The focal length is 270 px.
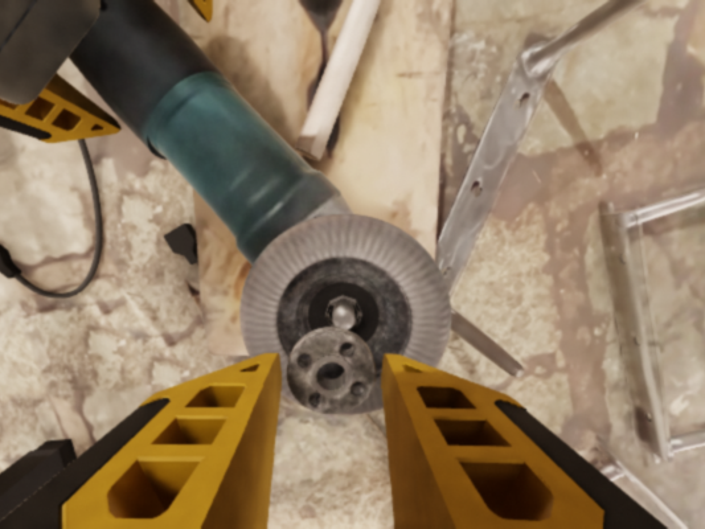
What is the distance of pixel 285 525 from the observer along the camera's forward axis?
40.3 centimetres

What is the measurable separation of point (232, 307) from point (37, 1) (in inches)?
7.21

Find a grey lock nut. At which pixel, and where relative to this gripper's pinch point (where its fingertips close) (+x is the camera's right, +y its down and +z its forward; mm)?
(337, 389), offset (2, 10, 1)

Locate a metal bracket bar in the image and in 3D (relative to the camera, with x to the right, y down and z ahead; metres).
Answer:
[495,138], at (0.162, -0.147, 0.337)

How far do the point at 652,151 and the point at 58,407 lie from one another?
2.765ft

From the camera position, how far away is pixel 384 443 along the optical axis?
0.392m

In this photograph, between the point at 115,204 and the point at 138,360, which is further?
the point at 138,360

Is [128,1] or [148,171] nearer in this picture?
[128,1]

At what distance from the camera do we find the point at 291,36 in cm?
17.8

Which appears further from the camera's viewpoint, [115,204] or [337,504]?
[337,504]

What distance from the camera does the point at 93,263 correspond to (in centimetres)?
31.6

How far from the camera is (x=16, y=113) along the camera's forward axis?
10.7cm

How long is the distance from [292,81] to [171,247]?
0.820 feet

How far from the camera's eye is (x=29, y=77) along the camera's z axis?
0.065m

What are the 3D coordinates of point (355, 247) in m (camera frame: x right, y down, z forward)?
(0.000, -0.007, 0.111)

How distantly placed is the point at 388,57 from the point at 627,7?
21.5 cm

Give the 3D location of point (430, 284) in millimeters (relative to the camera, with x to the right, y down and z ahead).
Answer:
(31, 9, 116)

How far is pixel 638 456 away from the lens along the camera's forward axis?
42.2 centimetres

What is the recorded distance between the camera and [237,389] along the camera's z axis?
0.216ft
